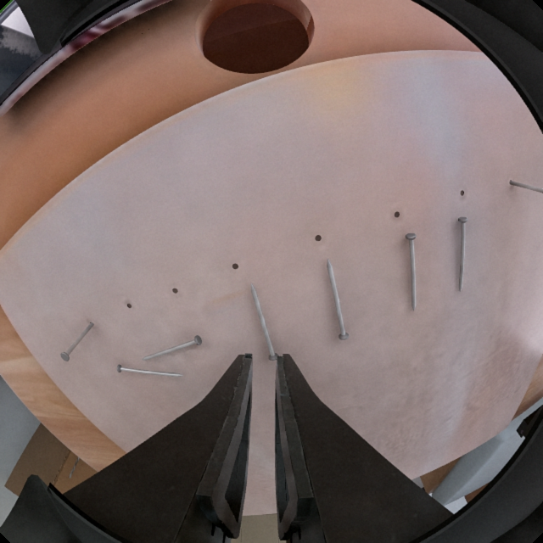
<question>Between the spot at pixel (378,352) and the spot at pixel (429,103), what's closest to the camera?</question>
<answer>the spot at pixel (429,103)</answer>
<question>At what distance from the camera does the silver nail @ (253,292) appear (cm)? A rough figure will do.</question>
<answer>10 cm</answer>
<question>Could you check if the spot at pixel (399,44) is closer to the camera than 3 cm? Write 1 for yes and 0 for no.</question>
<answer>0</answer>
